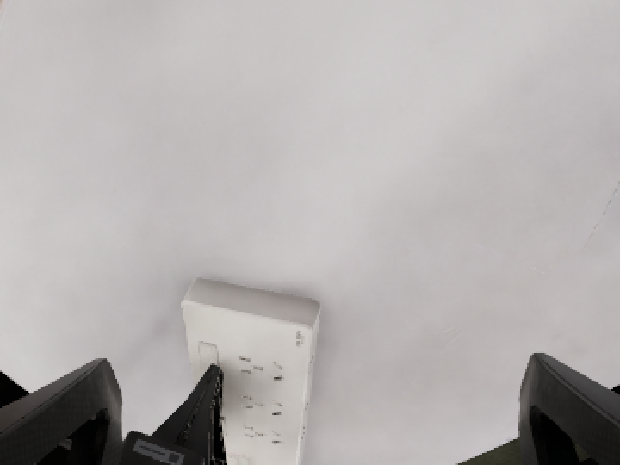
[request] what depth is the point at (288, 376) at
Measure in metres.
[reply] About 0.304 metres.
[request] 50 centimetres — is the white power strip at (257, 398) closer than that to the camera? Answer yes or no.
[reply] Yes.
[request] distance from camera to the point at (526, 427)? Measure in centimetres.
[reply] About 8.9 centimetres.
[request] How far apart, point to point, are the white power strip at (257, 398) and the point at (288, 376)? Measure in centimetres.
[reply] About 4.1 centimetres.
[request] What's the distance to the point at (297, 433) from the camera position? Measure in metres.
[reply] About 0.343 metres.
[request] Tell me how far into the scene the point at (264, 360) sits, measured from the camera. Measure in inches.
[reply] About 11.8 inches.
